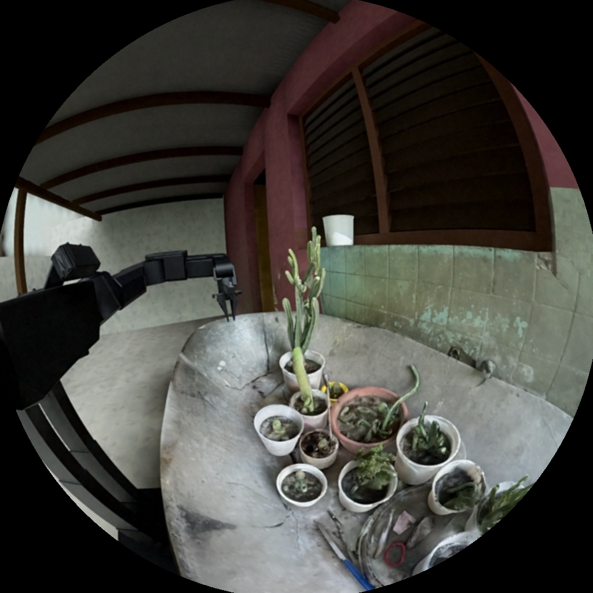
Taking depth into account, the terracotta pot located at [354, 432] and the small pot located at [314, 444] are 9.8 centimeters apart.
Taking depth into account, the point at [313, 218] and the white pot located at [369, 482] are 118.2 centimeters apart.
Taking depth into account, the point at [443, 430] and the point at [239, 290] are 70.3 centimeters apart.
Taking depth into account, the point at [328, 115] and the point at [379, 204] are 62.1 centimeters apart.
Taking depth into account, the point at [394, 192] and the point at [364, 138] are 29.9 centimeters apart.
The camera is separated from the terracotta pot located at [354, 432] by 40.4 centimeters.
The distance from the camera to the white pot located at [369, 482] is 27.0 centimeters.
